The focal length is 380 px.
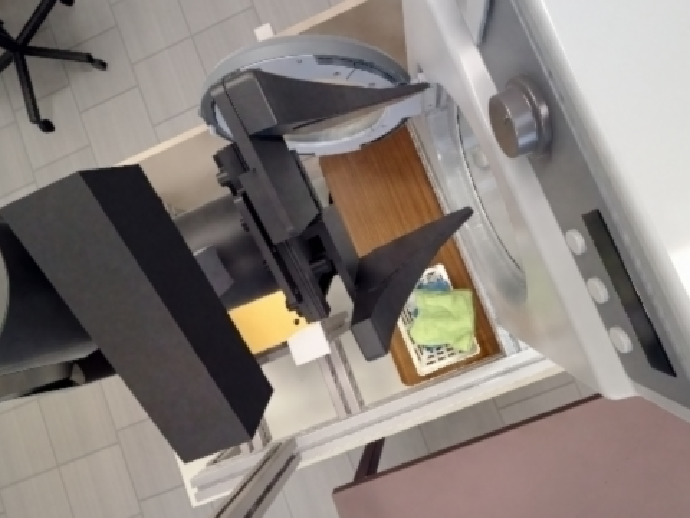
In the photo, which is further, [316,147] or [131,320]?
[316,147]

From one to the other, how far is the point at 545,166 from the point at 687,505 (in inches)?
32.83

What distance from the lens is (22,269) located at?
0.426ft

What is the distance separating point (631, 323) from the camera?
7.51 inches

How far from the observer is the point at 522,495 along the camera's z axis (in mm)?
704

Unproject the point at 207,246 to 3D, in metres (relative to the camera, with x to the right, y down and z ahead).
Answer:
(-0.061, -0.006, 0.181)

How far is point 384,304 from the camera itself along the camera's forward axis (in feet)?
0.584

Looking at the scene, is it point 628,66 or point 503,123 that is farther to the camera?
point 503,123

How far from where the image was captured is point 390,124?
498 mm

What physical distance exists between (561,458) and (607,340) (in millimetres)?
613

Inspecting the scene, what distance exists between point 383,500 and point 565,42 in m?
0.834

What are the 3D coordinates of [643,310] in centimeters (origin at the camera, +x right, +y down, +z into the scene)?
(14.8, 2.5, 17.4)

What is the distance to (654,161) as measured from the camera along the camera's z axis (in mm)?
151

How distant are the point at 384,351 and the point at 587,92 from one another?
14.5 centimetres

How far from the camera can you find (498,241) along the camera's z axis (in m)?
0.508

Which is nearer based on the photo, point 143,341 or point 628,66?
point 143,341

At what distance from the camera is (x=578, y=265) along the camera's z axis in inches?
9.13

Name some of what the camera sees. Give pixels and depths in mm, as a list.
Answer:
- green cloth [442, 320]: 562 mm
- white basket [439, 364]: 568 mm
- washing machine dial [518, 117]: 197 mm
- washing machine soap drawer [476, 20]: 228 mm
